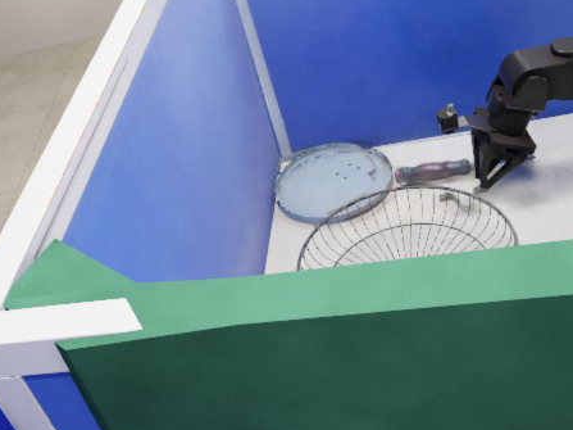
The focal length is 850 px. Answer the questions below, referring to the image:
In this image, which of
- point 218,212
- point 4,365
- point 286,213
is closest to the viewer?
point 4,365

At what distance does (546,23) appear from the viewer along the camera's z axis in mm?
1307

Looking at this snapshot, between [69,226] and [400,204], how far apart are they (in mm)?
743

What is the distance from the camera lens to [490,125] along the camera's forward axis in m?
1.225

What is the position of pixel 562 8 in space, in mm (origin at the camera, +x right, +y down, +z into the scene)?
(418, -313, 1290)

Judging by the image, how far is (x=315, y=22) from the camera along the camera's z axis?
1319 mm

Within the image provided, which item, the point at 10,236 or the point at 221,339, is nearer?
the point at 221,339

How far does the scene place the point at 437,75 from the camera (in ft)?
4.492

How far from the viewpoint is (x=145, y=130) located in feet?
2.812

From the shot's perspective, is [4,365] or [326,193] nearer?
[4,365]

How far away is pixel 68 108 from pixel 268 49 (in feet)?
2.123

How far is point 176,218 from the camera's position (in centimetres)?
91.5

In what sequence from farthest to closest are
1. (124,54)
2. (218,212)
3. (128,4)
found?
1. (218,212)
2. (128,4)
3. (124,54)

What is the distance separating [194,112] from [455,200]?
1.528ft

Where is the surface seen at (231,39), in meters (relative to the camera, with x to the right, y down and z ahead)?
(-0.081, -0.259, 1.248)

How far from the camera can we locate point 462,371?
0.491m

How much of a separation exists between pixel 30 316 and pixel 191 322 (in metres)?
0.115

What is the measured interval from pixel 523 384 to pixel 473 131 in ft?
2.672

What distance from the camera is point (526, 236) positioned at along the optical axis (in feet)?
3.949

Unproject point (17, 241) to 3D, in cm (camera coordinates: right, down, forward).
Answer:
(-19.3, 1.9, 60.5)

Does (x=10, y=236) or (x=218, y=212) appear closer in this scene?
(x=10, y=236)

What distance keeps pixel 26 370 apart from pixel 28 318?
3.3 cm

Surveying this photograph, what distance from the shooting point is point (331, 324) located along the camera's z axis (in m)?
0.477
